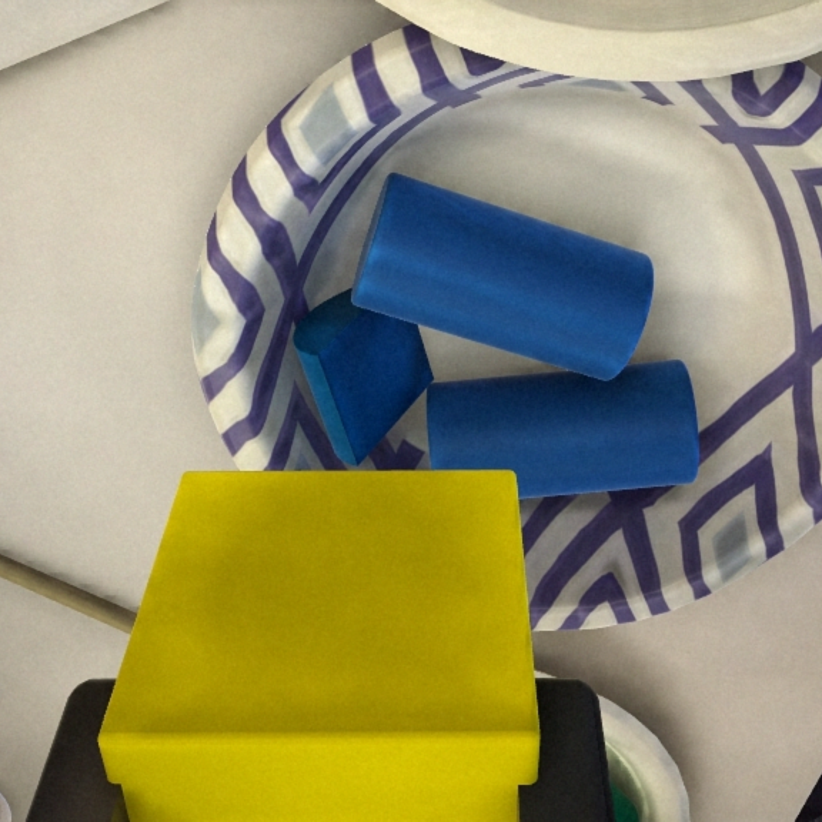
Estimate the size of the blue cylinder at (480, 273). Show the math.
Real span ≈ 6.1 cm
Endpoints: (366, 236), (644, 326)
Span in pixels = √((644 − 366)² + (326 − 236)²) = 292 px
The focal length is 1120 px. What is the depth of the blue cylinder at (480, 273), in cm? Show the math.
Distance from the camera = focal length × real span / span in pixels = 1120 × 6.1 / 292 = 23.4 cm
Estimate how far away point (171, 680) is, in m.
0.08
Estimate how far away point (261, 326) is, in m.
0.24
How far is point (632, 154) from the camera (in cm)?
24.1
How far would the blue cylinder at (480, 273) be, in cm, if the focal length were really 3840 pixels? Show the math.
Distance from the camera = focal length × real span / span in pixels = 3840 × 6.1 / 292 = 80.2 cm
